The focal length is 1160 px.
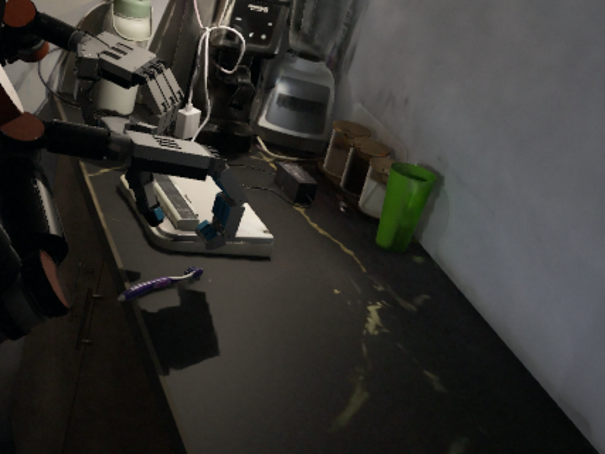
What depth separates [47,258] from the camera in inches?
59.91

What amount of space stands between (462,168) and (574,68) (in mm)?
353

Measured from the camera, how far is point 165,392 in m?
1.49

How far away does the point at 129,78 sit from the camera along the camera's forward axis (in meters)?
2.11

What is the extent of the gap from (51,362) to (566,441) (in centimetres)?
114.7

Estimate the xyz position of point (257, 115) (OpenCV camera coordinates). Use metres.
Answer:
(-0.096, -0.235, 2.454)

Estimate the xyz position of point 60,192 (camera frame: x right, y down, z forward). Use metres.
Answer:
(-0.514, -0.074, 2.467)

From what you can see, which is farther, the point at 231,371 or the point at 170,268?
the point at 170,268

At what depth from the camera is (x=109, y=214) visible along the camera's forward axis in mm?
1958

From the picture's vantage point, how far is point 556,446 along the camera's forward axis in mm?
1623

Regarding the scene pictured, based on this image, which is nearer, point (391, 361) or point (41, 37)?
point (391, 361)

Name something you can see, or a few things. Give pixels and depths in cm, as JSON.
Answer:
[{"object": "green cup", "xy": [408, 197], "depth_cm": 207.8}, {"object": "black power adapter", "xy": [288, 176], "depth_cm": 225.1}]

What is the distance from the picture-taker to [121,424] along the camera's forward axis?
5.959 feet

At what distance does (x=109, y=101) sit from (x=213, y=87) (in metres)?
0.22

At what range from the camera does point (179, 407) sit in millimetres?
1468

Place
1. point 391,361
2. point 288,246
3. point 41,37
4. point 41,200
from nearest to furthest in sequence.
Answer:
point 41,200 < point 391,361 < point 288,246 < point 41,37

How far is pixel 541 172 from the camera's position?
1.84m

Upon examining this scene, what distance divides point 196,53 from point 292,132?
263 millimetres
